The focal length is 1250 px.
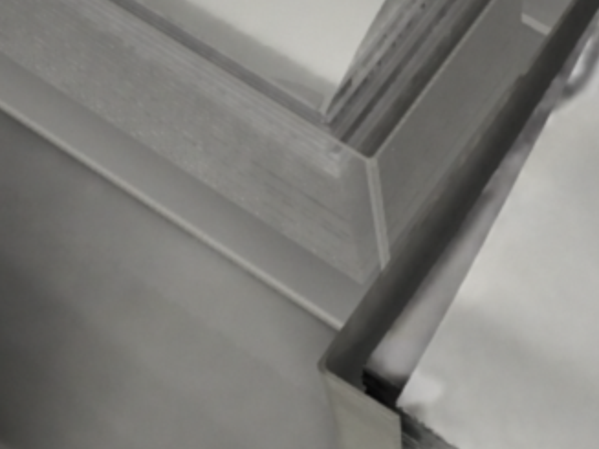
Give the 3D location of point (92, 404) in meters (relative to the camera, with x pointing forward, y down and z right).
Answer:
(0.401, 0.057, -0.065)

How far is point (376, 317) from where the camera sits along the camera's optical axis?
12.01 inches

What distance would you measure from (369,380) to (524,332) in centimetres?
4.0

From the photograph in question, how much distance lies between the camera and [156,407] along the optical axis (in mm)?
398

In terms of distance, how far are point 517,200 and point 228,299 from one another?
13.2cm

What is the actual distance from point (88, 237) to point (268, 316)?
6.8 centimetres

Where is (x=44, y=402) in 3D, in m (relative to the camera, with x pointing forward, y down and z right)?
(0.403, 0.057, -0.081)

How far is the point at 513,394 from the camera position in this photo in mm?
290

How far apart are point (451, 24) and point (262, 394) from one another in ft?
0.438

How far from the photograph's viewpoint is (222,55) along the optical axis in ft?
0.984

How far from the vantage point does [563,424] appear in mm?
287

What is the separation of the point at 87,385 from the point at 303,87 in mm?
155

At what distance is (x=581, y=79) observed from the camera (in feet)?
1.017

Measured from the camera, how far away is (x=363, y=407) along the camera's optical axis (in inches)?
11.24

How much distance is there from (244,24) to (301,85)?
2.1 centimetres

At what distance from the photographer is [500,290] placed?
29.9 centimetres

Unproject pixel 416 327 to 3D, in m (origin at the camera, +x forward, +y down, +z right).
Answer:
(0.300, 0.025, 0.028)

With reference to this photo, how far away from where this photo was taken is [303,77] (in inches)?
11.53
